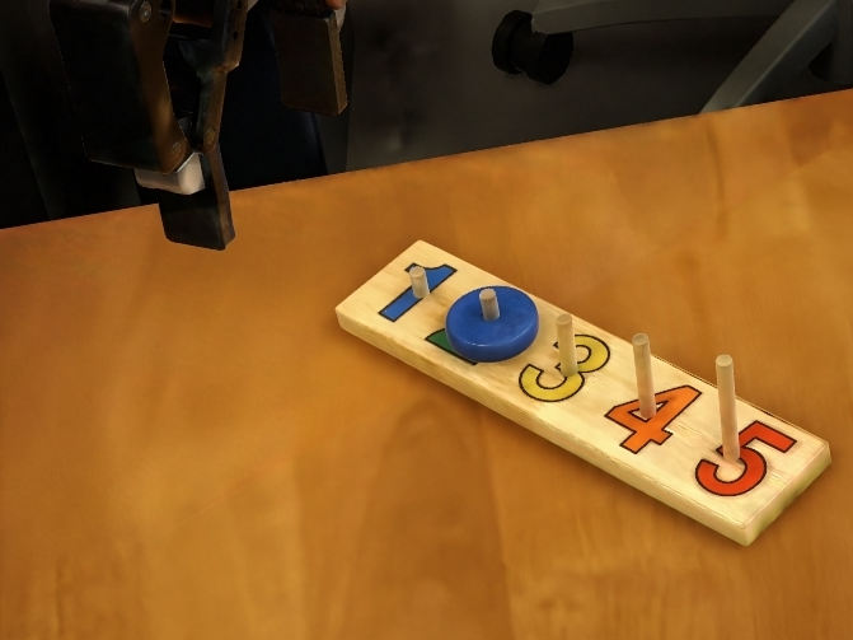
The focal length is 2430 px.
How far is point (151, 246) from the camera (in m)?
1.085
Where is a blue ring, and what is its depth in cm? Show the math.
Location: (481, 340)
Opposite edges: (444, 323), (538, 323)
Span in the image = 538 - 444 = 94 px
Physical span ≈ 3.8 cm
Distance from the camera = focal length × physical span / span in the image = 2430 × 3.8 / 94 = 98.2 cm
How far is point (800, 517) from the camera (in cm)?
91.9
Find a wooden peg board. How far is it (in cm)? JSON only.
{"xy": [544, 389], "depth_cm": 96.9}
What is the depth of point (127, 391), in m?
1.018
